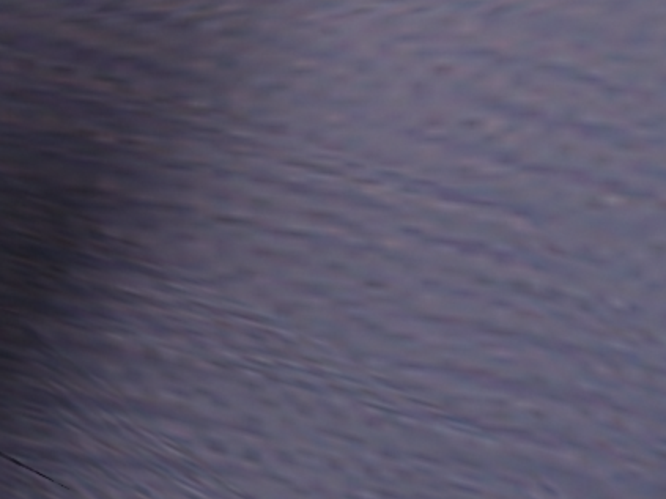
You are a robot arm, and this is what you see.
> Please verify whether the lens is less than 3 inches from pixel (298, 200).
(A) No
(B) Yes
A
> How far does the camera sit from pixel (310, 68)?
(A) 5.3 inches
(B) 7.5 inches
A
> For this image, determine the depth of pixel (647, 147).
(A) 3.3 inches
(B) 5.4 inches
B
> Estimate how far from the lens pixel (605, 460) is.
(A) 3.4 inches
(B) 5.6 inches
B
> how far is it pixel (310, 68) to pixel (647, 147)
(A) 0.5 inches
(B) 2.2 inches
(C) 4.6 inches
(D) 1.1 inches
D
